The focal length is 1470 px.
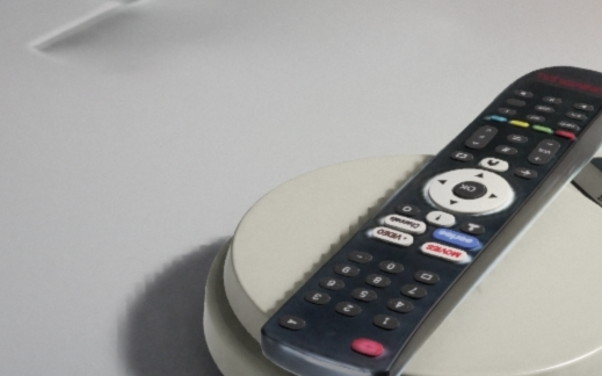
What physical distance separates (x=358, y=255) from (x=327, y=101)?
0.764 feet

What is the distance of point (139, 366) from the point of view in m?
0.515

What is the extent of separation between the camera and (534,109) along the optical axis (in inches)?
22.10

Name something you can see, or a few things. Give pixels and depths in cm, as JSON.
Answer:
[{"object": "black tv remote", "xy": [334, 337], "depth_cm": 44.4}]

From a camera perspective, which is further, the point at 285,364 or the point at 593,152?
the point at 593,152

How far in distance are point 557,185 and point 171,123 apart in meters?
0.211

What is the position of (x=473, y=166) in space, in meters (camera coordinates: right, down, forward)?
(0.062, -0.008, 0.527)

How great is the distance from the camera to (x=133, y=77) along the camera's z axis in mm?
720

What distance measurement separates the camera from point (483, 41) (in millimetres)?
773

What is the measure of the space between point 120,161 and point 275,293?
0.576ft

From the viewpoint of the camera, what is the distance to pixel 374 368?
0.431 meters

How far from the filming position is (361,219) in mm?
533

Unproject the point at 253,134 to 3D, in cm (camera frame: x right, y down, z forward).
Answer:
(-2.2, -2.5, 67.1)

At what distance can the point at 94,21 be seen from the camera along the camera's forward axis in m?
0.779

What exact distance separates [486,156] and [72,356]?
164mm

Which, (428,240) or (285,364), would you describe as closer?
(285,364)

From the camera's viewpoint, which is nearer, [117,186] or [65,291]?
[65,291]

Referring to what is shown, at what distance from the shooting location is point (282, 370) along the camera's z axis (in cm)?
47.5
